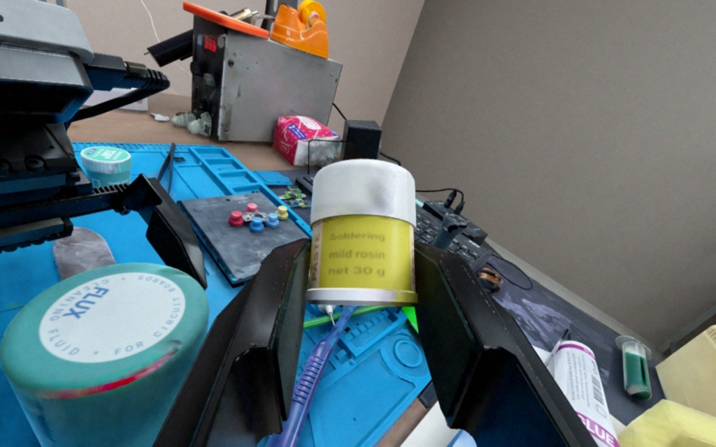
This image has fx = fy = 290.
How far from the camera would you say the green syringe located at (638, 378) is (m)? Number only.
0.271
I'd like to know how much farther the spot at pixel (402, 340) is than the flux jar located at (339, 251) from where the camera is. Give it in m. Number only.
0.166
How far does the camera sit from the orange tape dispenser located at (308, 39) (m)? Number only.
0.483
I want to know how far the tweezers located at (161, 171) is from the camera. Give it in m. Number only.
0.337
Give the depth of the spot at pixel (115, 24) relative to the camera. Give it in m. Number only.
1.302
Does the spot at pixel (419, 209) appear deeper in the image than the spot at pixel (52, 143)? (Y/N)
Y
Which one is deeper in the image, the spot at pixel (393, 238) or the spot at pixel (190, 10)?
spot at pixel (190, 10)
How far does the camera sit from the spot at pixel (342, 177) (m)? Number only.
0.082
